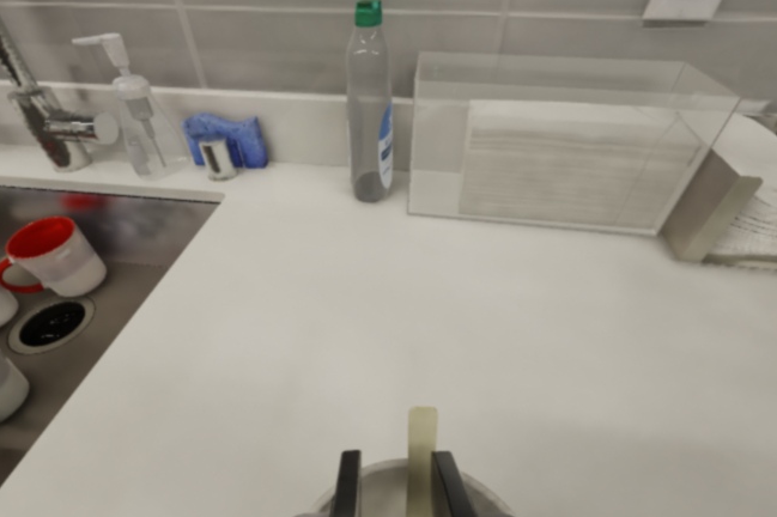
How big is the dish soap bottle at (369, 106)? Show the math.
Real span ≈ 19.9 cm
Edge pixels: (369, 27), (369, 203)
Span in the image = 203 - 27 = 176 px
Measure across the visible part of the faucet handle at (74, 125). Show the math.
Real span ≈ 10.0 cm
Edge pixels: (44, 123), (118, 129)
Span in the image = √((118 - 44)² + (129 - 123)²) = 74 px
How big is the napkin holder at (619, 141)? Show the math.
Real span ≈ 30.7 cm
Edge pixels: (410, 135), (709, 151)
Span in the image = √((709 - 410)² + (151 - 135)²) = 299 px
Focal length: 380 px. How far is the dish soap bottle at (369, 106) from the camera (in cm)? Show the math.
Depth = focal length × real span / span in the image = 380 × 19.9 / 176 = 43.0 cm
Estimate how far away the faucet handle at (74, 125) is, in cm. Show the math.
Depth = focal length × real span / span in the image = 380 × 10.0 / 74 = 51.4 cm
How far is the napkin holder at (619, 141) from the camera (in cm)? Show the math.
Depth = focal length × real span / span in the image = 380 × 30.7 / 299 = 39.0 cm
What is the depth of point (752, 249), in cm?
40.4
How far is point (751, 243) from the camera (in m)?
0.400
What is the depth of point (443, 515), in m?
0.106
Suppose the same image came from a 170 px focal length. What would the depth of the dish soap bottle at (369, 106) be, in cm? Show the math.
Depth = focal length × real span / span in the image = 170 × 19.9 / 176 = 19.2 cm
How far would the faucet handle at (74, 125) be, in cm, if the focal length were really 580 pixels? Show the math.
Depth = focal length × real span / span in the image = 580 × 10.0 / 74 = 78.4 cm
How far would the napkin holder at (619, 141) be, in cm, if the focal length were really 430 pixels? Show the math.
Depth = focal length × real span / span in the image = 430 × 30.7 / 299 = 44.2 cm
